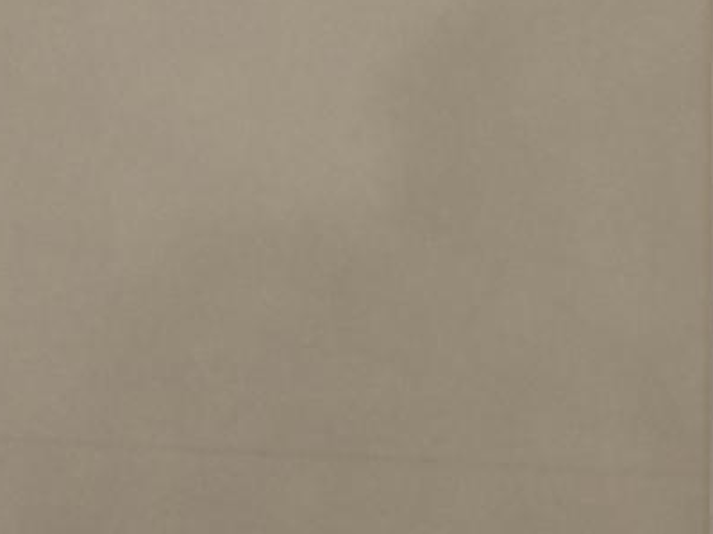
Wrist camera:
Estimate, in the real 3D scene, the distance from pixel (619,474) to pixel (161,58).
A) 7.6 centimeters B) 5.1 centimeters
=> A) 7.6 centimeters
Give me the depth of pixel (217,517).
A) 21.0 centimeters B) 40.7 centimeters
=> A) 21.0 centimeters
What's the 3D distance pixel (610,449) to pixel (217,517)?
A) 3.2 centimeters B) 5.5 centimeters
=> B) 5.5 centimeters
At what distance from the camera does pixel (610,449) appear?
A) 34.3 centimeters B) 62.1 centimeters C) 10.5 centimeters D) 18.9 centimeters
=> D) 18.9 centimeters
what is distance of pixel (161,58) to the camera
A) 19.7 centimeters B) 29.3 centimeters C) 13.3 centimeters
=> A) 19.7 centimeters
